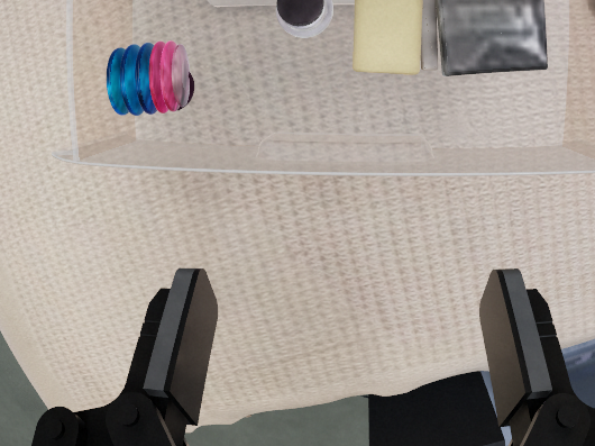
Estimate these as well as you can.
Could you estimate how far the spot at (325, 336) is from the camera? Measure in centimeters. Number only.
37.0
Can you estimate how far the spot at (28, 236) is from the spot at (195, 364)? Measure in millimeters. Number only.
355
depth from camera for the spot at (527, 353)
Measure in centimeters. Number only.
9.2
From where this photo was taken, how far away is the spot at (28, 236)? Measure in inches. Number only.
15.1
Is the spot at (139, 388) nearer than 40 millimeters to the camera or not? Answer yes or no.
No
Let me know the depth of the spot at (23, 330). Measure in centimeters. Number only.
42.2
